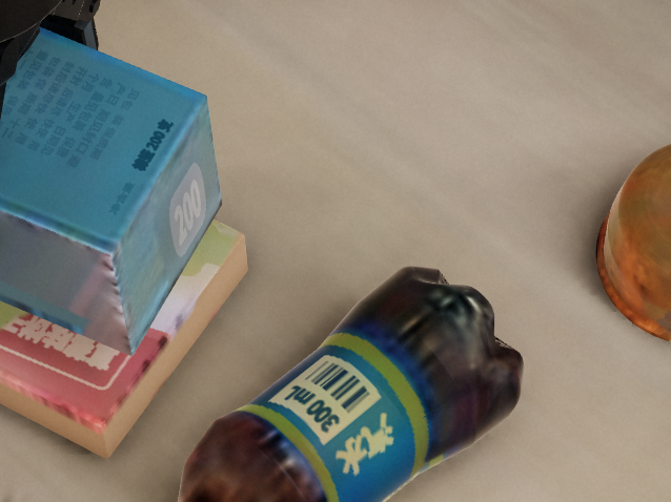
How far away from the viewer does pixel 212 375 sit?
1.00 m

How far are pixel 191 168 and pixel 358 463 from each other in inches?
4.65

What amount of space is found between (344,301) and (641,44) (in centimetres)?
17.0

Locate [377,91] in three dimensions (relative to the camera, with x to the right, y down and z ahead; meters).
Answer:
(0.017, -0.064, 1.062)

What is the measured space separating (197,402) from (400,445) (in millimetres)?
100

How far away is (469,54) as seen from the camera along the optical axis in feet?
3.51

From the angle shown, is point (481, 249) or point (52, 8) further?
point (481, 249)

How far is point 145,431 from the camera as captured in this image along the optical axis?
985 mm

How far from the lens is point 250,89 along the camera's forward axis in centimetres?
106.3

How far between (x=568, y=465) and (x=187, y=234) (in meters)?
0.17

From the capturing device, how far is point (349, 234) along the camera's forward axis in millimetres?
1028

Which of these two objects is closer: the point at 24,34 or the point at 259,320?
the point at 24,34

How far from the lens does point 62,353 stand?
97.3 centimetres

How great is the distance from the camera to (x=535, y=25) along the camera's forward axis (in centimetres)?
107.7

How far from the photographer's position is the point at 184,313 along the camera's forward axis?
0.98m

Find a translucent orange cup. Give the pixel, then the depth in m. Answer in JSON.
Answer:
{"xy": [669, 220], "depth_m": 0.978}

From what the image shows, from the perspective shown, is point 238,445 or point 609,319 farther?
point 609,319

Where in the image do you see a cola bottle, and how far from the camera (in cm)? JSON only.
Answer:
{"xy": [298, 481], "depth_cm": 90.7}

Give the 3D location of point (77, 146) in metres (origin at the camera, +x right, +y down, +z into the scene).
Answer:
(-0.087, -0.035, 0.892)
